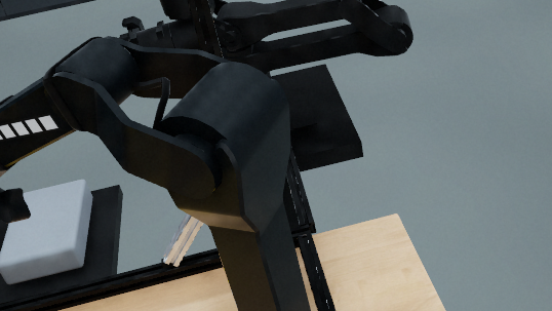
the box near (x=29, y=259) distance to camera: 37 in.
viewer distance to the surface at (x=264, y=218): 16 in.
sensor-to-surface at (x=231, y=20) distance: 41 in.
